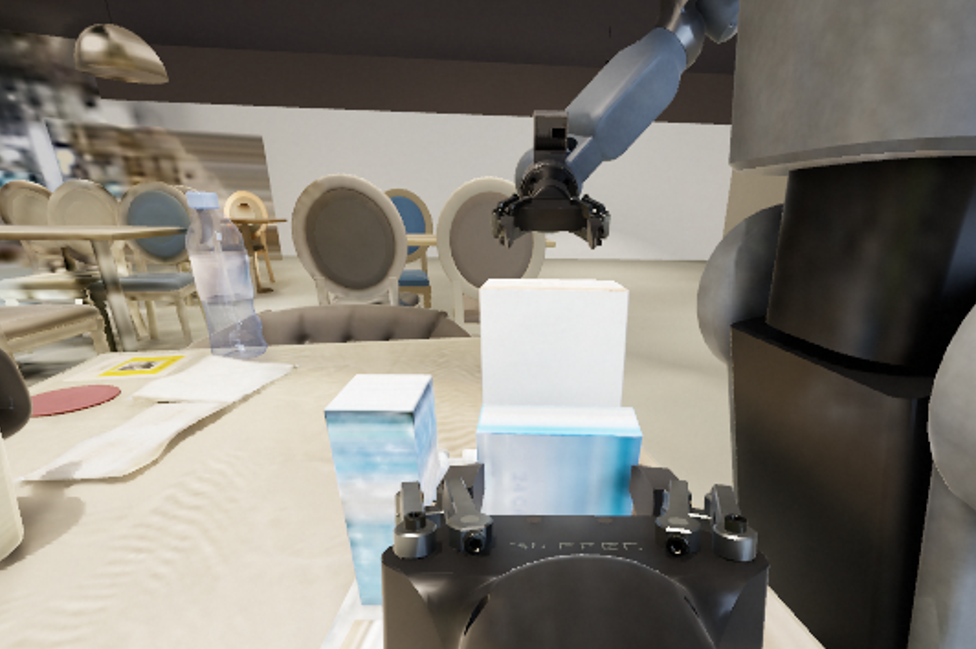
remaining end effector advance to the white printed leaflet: 1.0 cm
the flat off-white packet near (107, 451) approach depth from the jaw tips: 16.6 cm
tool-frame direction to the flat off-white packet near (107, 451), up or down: down
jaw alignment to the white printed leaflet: 10.9 cm left; 8.2 cm down
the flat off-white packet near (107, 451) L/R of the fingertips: left
